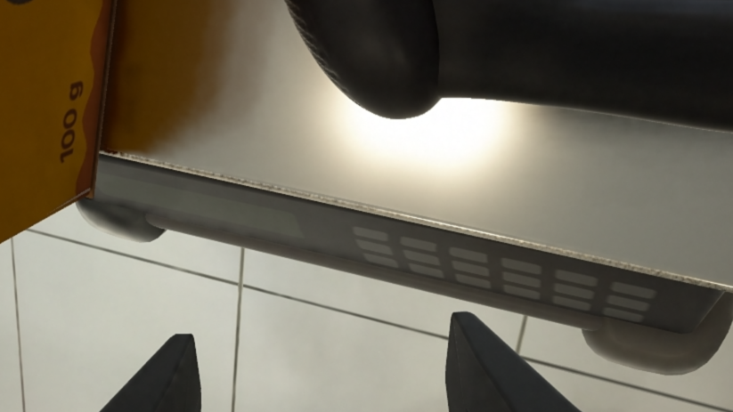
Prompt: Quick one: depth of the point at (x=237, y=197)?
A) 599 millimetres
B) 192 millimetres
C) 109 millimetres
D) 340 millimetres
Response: D) 340 millimetres

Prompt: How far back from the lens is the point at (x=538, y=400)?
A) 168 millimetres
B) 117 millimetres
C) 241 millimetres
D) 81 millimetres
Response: D) 81 millimetres

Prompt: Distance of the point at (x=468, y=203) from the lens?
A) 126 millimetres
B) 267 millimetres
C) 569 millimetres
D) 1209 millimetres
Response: B) 267 millimetres

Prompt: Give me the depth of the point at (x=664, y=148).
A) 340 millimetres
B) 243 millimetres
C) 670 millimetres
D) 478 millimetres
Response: B) 243 millimetres

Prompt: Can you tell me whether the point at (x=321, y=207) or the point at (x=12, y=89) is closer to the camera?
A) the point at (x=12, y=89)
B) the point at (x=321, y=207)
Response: A) the point at (x=12, y=89)

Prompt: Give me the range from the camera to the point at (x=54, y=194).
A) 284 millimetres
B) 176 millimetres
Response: A) 284 millimetres

